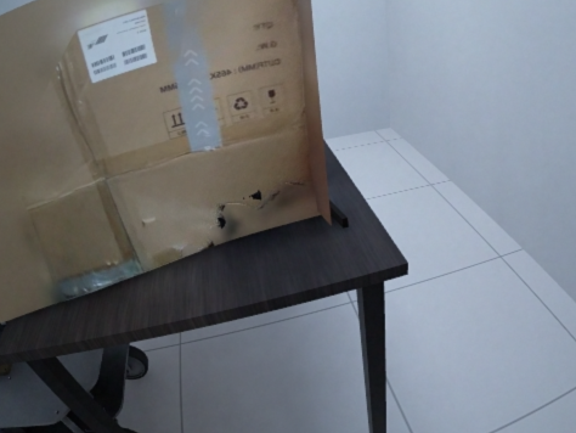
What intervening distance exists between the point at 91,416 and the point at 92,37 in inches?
28.81

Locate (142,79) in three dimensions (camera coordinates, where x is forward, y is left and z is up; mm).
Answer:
(527, 216, 196)

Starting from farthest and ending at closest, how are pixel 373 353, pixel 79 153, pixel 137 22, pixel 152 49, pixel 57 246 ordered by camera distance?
pixel 373 353 → pixel 57 246 → pixel 79 153 → pixel 152 49 → pixel 137 22

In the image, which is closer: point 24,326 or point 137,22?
point 137,22

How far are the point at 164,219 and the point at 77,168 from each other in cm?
17.7

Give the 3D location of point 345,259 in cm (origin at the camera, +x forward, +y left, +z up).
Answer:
(62.1, -9.2, -6.9)

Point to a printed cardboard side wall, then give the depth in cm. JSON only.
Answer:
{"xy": [52, 183], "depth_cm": 57.7}

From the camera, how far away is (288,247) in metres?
0.673

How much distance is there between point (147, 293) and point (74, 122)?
29.9cm

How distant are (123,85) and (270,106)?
9.22 inches

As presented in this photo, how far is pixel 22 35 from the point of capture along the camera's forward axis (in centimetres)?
41.5

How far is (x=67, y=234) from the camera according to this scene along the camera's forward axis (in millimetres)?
620

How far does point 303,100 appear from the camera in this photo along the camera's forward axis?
62.5 centimetres

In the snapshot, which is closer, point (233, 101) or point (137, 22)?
point (137, 22)

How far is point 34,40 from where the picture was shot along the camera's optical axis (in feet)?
1.401

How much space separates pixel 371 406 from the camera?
865 mm

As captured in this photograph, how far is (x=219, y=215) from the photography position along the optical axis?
697mm

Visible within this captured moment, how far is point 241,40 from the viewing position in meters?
0.537
